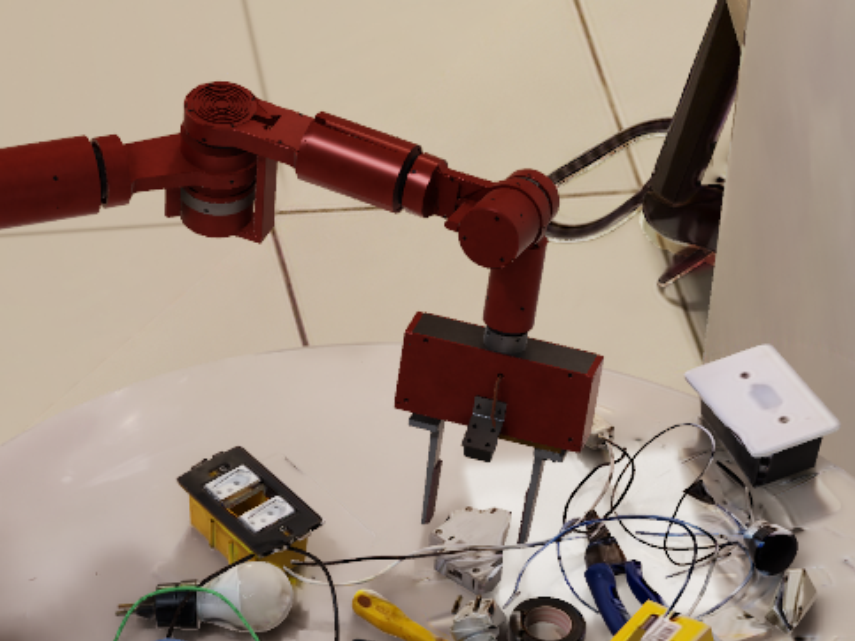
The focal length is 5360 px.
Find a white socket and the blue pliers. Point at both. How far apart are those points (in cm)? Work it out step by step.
White socket: pixel (751, 413), depth: about 462.0 cm
Blue pliers: pixel (600, 583), depth: about 450.4 cm
Difference across the image: about 19.5 cm
Depth difference = 462.0 - 450.4 = 11.6 cm
Distance = sqrt(difference across the image^2 + depth difference^2) = sqrt(19.5^2 + 11.6^2) = 22.7 cm
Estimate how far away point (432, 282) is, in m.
5.939
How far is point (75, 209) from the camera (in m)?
4.410
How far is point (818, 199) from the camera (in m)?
5.191
